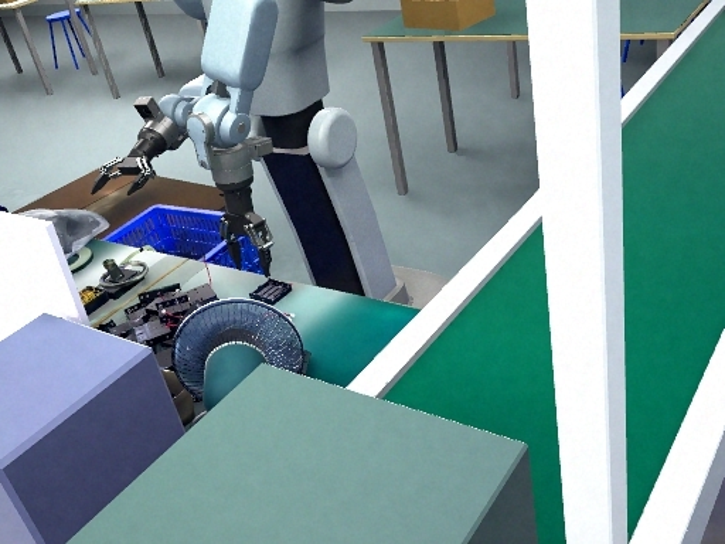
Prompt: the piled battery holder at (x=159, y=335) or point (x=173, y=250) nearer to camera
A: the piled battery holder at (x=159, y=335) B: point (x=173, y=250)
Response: A

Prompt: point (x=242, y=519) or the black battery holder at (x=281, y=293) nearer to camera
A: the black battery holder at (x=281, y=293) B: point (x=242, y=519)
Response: B

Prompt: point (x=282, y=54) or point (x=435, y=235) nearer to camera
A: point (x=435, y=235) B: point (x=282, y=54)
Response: B

